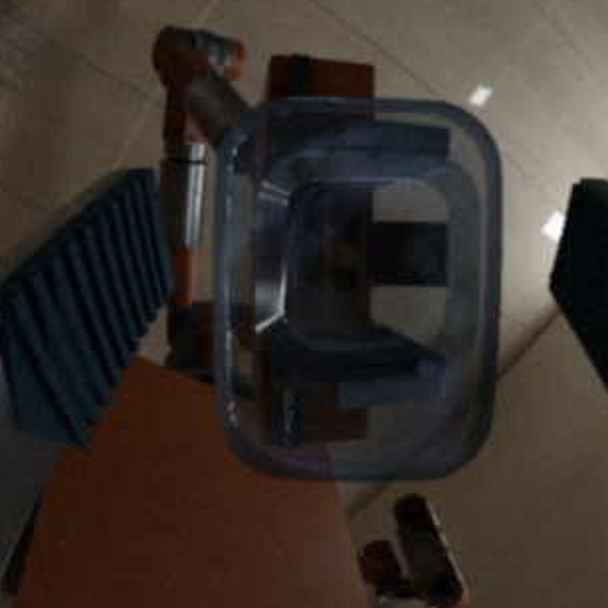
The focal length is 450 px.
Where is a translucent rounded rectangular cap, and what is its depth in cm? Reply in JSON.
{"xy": [397, 214], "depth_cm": 9.7}
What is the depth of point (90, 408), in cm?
4.9
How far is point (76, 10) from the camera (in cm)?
66.2
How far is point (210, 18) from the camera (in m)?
0.739
